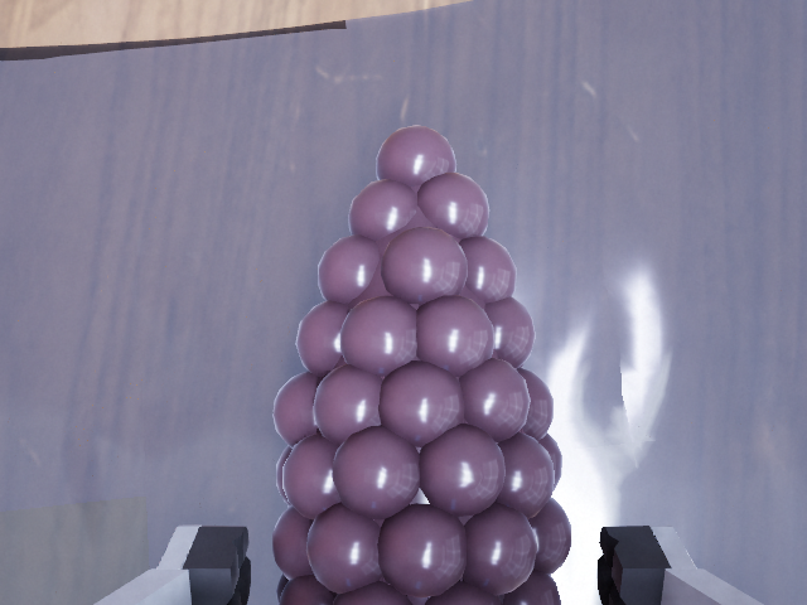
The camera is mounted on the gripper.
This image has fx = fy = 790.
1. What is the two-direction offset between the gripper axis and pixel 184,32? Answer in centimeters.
Left 6.8 cm, up 10.9 cm
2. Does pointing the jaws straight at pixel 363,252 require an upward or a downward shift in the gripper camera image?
Up
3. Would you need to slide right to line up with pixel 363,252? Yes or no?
No
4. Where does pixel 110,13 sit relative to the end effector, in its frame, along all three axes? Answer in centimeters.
Left 9.1 cm, up 11.4 cm, forward 9.9 cm
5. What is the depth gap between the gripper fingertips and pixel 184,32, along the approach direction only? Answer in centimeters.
Roughly 9.6 cm
